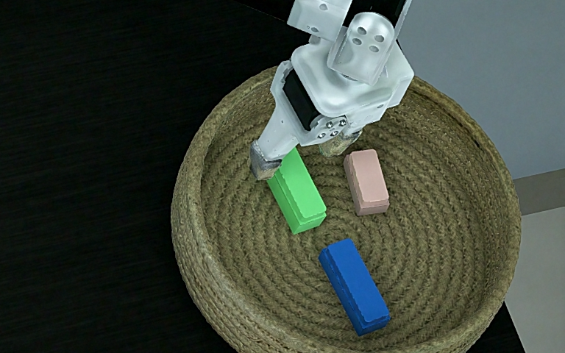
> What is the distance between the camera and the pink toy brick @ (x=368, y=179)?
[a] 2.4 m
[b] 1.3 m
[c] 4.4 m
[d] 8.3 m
b
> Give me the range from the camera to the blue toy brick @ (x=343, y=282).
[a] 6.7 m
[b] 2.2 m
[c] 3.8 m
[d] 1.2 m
d
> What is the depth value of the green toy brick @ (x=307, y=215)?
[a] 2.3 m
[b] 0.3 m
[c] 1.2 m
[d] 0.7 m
c
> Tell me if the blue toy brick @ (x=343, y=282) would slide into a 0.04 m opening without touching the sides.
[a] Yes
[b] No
a
